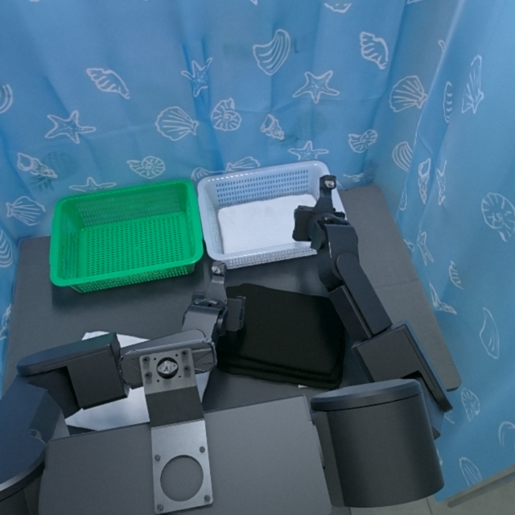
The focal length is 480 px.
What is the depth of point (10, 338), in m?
1.15
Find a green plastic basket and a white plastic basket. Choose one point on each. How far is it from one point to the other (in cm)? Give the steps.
Green plastic basket: at (72, 218), depth ≈ 127.2 cm
White plastic basket: at (206, 188), depth ≈ 126.2 cm
Gap in the image plane ≈ 36.2 cm
Depth gap = 127.2 - 126.2 = 1.0 cm
Total distance = √(gap in the image plane² + depth gap²) = √(36.2² + 1.0²) = 36.2 cm
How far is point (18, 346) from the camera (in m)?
1.14
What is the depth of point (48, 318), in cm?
117.3
